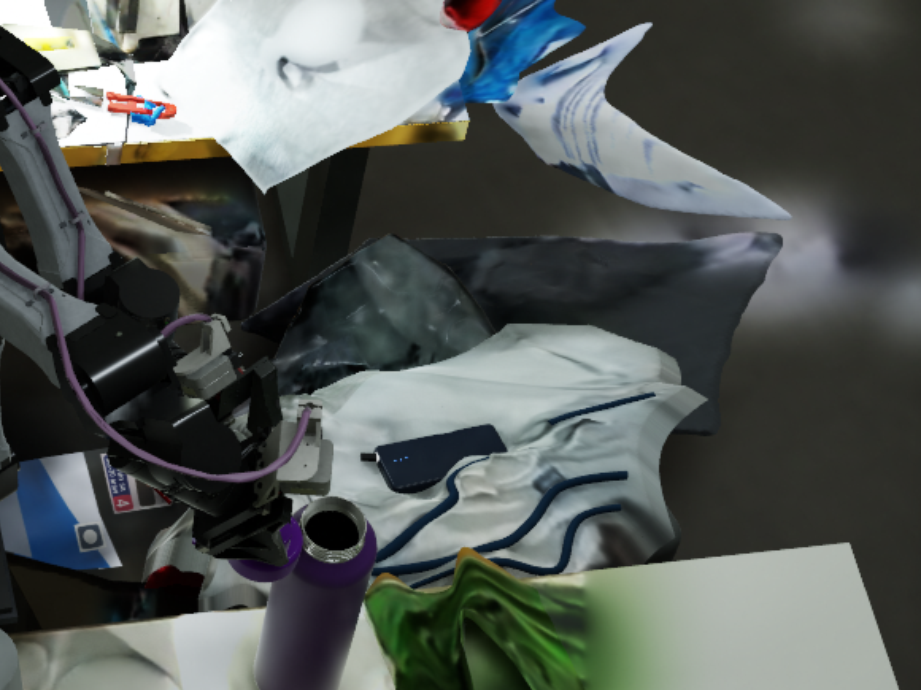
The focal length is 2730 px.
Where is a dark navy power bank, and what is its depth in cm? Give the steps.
Position in the image: (440, 456)
Edges: (380, 472), (505, 447)
Size in pixels = √((505 − 380)² + (472 − 447)²) = 127 px
Real size ≈ 14.4 cm
Depth = focal length × real size / size in pixels = 2730 × 14.4 / 127 = 309.5 cm
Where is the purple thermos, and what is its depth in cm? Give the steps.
Position in the image: (346, 555)
Edges: (270, 591), (358, 616)
Size in pixels = √((358 − 270)² + (616 − 591)²) = 91 px
Real size ≈ 8.7 cm
Depth = focal length × real size / size in pixels = 2730 × 8.7 / 91 = 261.0 cm
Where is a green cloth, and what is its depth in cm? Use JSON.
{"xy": [416, 630], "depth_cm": 275.2}
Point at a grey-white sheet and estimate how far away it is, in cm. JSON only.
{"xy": [289, 67], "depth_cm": 308.5}
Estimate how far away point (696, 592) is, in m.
2.83
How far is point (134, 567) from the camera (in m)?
3.04
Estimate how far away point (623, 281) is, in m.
3.57
